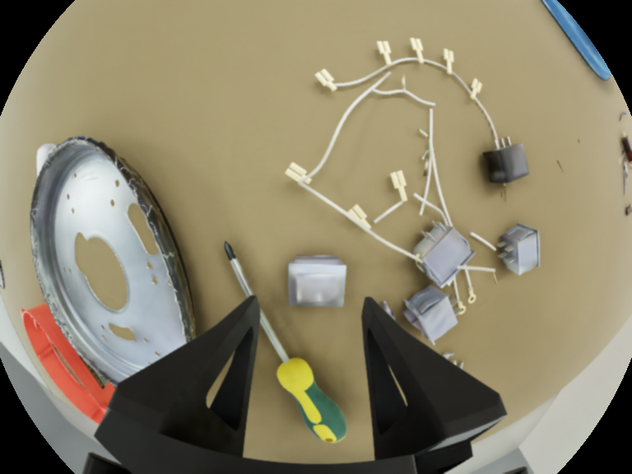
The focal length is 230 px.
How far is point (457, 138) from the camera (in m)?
0.123
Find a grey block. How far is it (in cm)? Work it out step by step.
Position in the image: (327, 284)
Edges: (288, 279), (345, 281)
Apparent span = sqrt((345 - 288)^2 + (281 - 279)^2) = 57 px
Real span ≈ 3.0 cm
Distance = focal length * real span / apparent span = 230 * 3.0 / 57 = 12.1 cm
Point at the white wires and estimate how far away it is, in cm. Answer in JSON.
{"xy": [291, 174], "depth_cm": 11.8}
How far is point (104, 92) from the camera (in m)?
0.114
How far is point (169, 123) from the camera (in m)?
0.124
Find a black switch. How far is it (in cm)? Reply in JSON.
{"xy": [511, 165], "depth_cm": 10.5}
